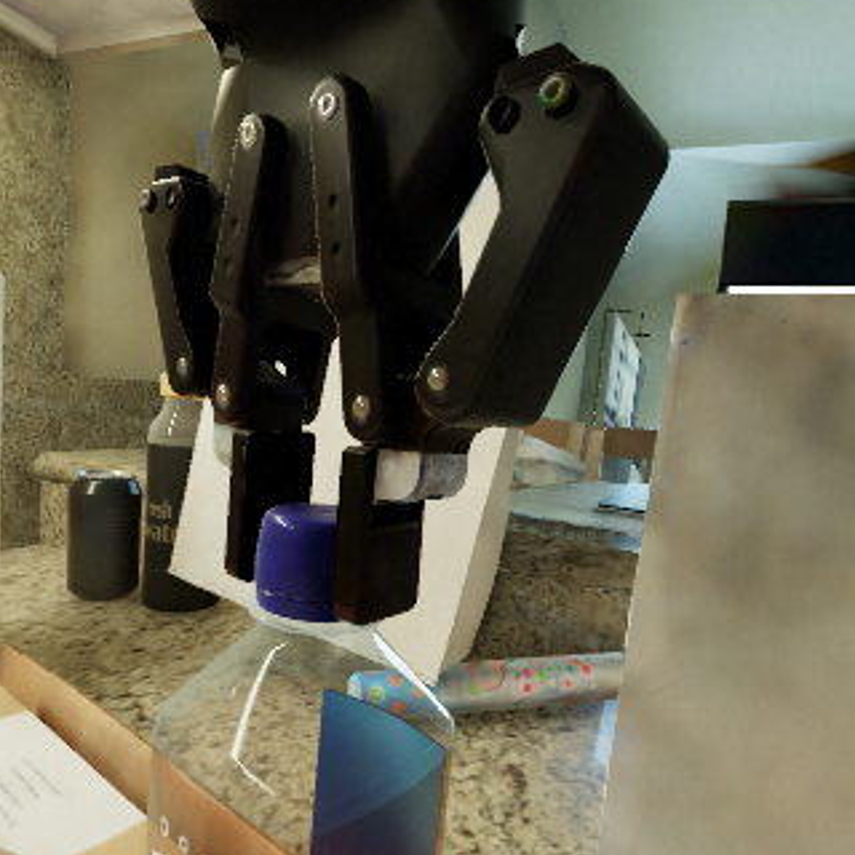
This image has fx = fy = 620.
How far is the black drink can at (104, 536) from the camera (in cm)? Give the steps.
Real span ≈ 12.4 cm
Edges: (104, 470), (104, 600)
Span in pixels = 600 − 470 = 130 px
Depth = focal length × real span ÷ span in pixels = 620 × 12.4 ÷ 130 = 59.1 cm
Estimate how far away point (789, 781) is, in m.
0.170
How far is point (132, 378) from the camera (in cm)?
90.7
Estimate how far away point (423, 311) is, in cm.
12.8
